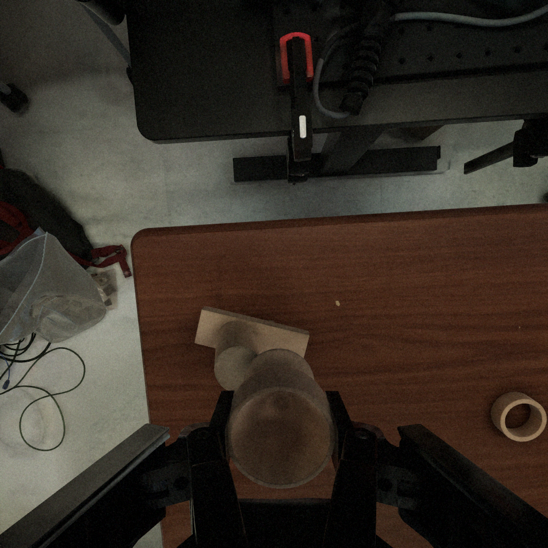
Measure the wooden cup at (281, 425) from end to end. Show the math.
True span: about 6.9 cm
Opposite edges: (281, 348), (281, 488)
Span in the image = 488 - 348 = 140 px
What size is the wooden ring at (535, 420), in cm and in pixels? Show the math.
True span: about 4.0 cm
Opposite edges: (502, 432), (534, 400)
Span in the image = sqrt((534 - 502)^2 + (432 - 400)^2) = 45 px
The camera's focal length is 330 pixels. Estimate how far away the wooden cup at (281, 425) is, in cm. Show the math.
Distance = focal length * true span / span in the image = 330 * 6.9 / 140 = 16.3 cm
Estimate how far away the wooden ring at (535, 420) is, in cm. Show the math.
Distance = focal length * true span / span in the image = 330 * 4.0 / 45 = 29.3 cm
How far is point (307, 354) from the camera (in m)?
0.316
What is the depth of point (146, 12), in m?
0.317
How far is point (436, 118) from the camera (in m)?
0.318
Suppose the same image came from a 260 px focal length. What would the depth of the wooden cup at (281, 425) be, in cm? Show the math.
Distance = focal length * true span / span in the image = 260 * 6.9 / 140 = 12.8 cm
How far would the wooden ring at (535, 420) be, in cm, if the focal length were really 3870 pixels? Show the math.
Distance = focal length * true span / span in the image = 3870 * 4.0 / 45 = 344.0 cm
